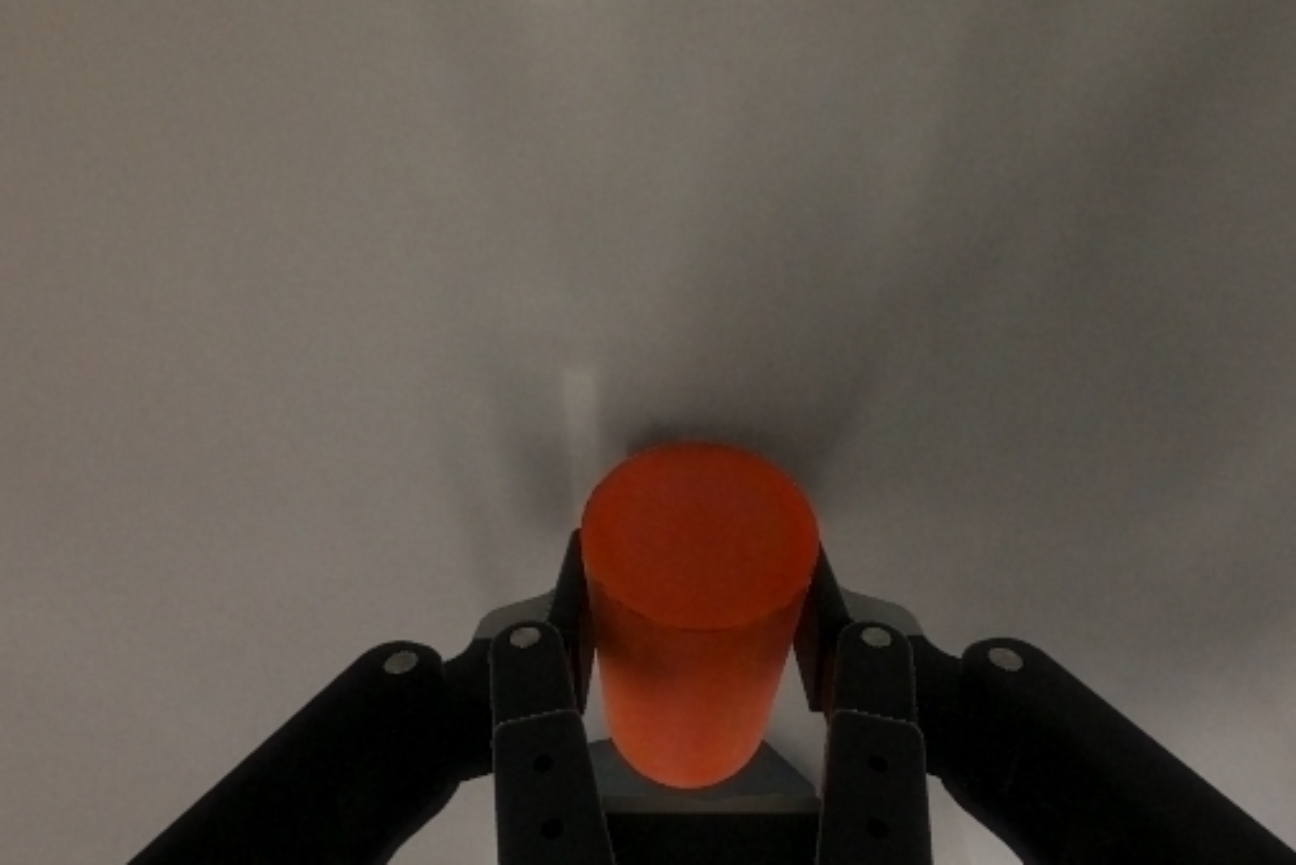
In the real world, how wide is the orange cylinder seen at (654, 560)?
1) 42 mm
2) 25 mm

1) 42 mm

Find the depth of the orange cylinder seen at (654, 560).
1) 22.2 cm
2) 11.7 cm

2) 11.7 cm

